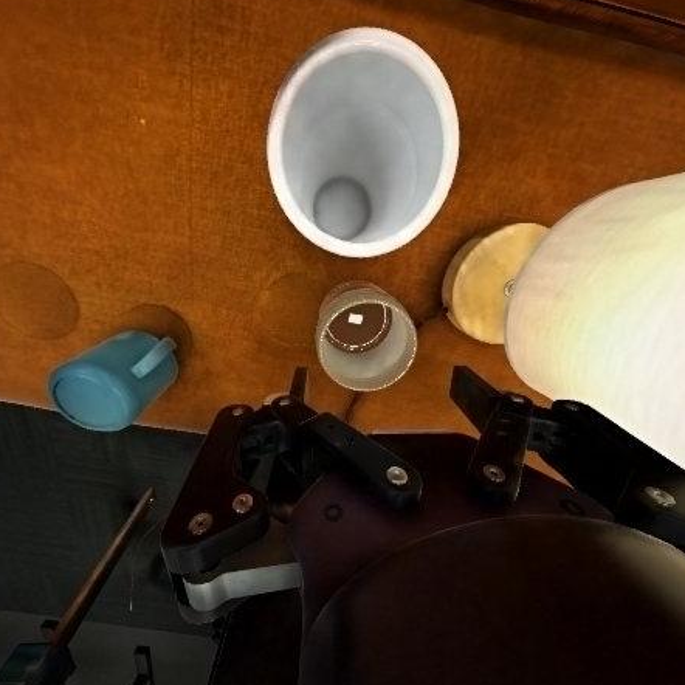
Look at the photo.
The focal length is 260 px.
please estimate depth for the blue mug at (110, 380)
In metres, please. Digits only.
0.231
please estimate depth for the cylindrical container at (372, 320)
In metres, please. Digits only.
0.305
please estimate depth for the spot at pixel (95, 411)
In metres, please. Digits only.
0.243
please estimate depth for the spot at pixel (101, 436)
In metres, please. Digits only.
0.903
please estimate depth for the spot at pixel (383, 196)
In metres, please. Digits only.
0.221
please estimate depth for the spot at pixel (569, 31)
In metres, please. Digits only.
0.257
